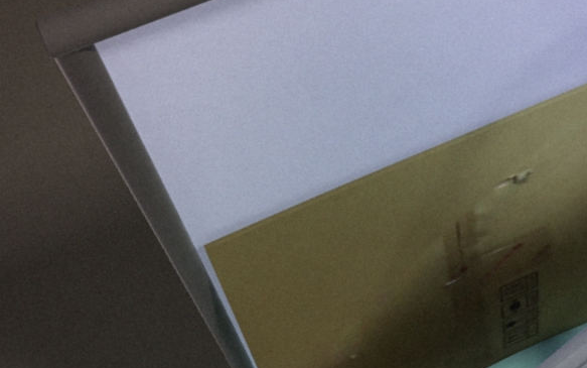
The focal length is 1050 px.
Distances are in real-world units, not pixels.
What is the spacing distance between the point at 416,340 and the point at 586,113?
276mm

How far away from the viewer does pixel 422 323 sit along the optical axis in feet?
2.979

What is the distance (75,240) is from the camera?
6.307ft

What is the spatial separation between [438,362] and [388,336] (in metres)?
0.095

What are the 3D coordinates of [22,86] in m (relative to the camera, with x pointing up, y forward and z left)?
(0.189, 2.060, 0.522)

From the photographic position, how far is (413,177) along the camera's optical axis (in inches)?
28.96

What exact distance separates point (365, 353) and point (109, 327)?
3.359ft

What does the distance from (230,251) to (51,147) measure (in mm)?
1351

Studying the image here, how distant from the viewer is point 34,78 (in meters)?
2.065

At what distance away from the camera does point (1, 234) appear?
193.9 centimetres

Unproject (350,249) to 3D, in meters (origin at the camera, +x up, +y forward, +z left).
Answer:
(-0.048, 0.777, -0.043)

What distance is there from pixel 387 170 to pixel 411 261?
0.132 meters

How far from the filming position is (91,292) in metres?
1.880

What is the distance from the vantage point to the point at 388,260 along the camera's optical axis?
2.661ft

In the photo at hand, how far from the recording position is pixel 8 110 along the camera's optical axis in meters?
2.041

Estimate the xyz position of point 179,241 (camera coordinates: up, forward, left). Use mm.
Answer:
(-36, 668, 71)

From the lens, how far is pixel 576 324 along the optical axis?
1027 mm
